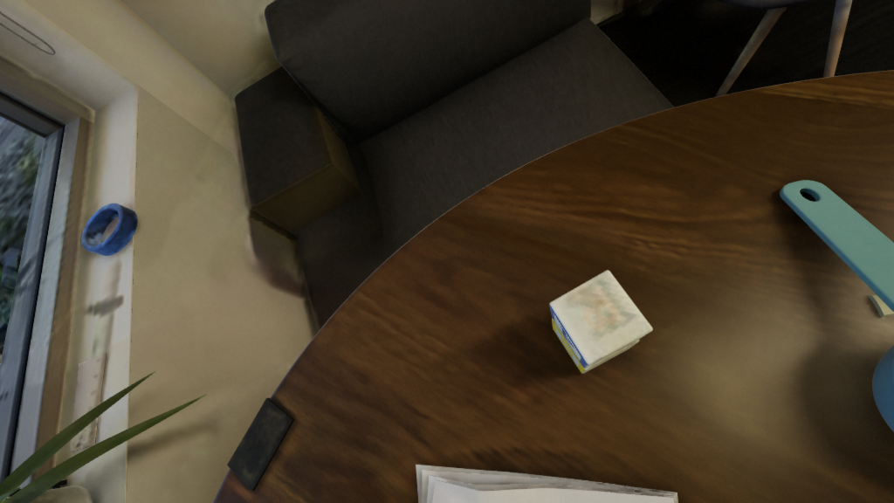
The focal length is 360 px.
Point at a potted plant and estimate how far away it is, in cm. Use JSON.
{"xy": [42, 491], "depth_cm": 34.6}
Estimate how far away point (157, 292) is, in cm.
67.5
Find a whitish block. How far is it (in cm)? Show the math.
Pixel: (585, 317)
Endpoints: (565, 338), (630, 298)
Size in the image = sqrt((630 - 565)^2 + (338 - 298)^2) = 76 px
Real size ≈ 3.2 cm
Depth = focal length * real size / size in the image = 360 * 3.2 / 76 = 15.2 cm
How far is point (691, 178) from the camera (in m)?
0.216
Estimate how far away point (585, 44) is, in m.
1.101
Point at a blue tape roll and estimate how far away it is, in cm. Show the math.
Pixel: (125, 215)
Endpoints: (97, 253), (122, 205)
Size in the image = sqrt((122 - 97)^2 + (253 - 205)^2) = 54 px
Real size ≈ 9.8 cm
Depth = focal length * real size / size in the image = 360 * 9.8 / 54 = 65.3 cm
